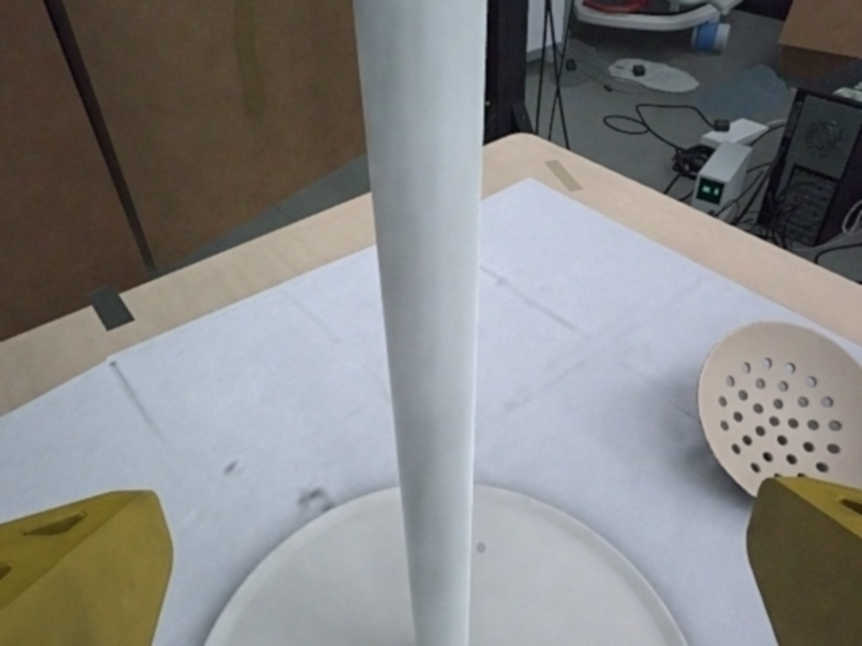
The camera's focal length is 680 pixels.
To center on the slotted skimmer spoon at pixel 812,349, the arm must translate right.
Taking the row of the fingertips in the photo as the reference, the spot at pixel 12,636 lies below it.
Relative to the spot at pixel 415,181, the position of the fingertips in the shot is lower.
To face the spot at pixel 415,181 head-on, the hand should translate 1 cm to the left and 4 cm up.
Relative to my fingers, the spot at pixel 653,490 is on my right.
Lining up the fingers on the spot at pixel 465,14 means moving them 0 cm to the right and 6 cm up.
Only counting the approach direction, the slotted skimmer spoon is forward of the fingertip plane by 25 cm.
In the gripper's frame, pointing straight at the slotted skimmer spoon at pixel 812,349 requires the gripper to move down.
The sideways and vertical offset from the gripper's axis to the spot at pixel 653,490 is 11 cm to the right and 19 cm down.
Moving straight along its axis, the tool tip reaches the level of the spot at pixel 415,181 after 3 cm.
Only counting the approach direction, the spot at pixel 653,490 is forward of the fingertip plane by 20 cm.
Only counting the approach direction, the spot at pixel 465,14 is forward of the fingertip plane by 3 cm.
